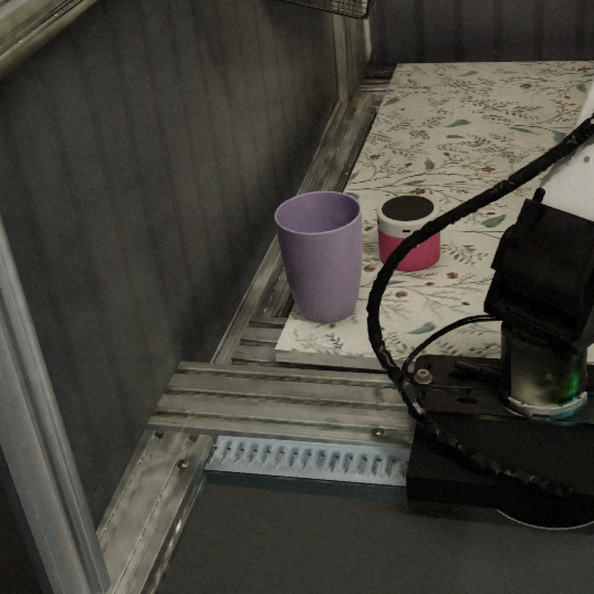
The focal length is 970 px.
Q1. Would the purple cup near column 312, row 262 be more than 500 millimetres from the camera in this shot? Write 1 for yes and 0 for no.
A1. 1

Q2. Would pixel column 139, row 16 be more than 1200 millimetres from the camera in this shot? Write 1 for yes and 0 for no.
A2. 0

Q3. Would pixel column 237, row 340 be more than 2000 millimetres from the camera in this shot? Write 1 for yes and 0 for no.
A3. 0

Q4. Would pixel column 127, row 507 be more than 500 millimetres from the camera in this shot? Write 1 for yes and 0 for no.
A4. 1

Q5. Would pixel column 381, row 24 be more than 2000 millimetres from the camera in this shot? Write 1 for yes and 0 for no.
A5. 0

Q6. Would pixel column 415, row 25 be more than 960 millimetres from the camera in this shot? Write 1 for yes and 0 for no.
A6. 1

